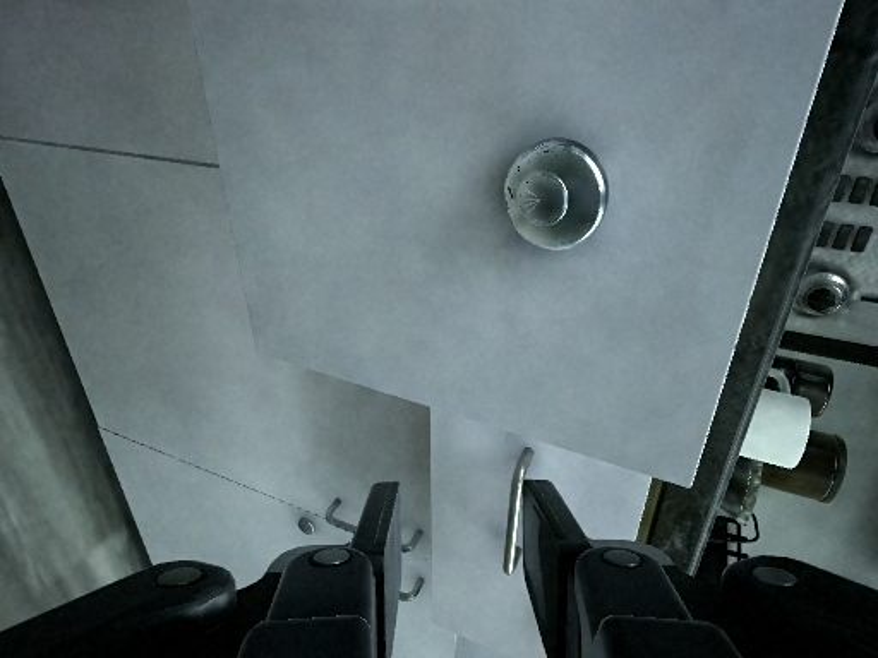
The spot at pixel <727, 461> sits 0.384 metres from the camera.
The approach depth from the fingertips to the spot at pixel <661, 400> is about 0.021 metres.
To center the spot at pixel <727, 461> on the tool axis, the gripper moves 0.197 metres right and 0.050 metres down.
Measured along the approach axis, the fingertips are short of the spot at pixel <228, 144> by 0.047 metres.
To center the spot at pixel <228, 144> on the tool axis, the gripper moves 0.069 metres left and 0.100 metres up.
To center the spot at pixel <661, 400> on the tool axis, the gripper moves 0.052 metres right and 0.026 metres up.
